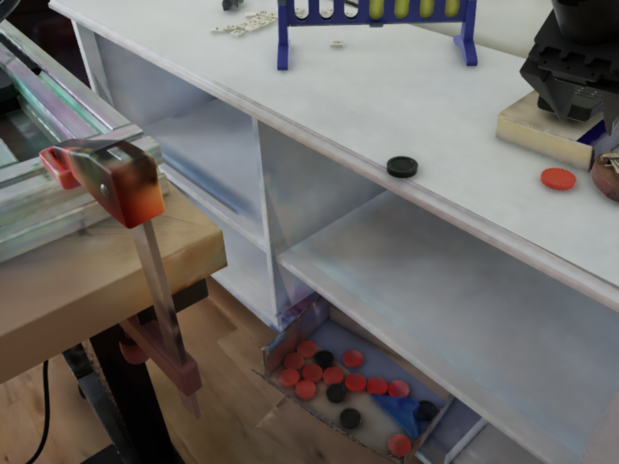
closer to camera: the box at x=374, y=358 or the red disc at x=549, y=176? Closer: the red disc
closer to camera: point x=494, y=350 or the black disc at x=409, y=163? Closer: the black disc at x=409, y=163
closer to camera: point x=120, y=35 or point x=42, y=333? Closer: point x=42, y=333
closer to camera: point x=318, y=137 or point x=139, y=223? Closer: point x=139, y=223
closer to camera: point x=391, y=14 or point x=575, y=227? Closer: point x=575, y=227
Find the real distance, not the image one, between point x=42, y=333 and point x=318, y=137. My estimate is 41.1 cm.
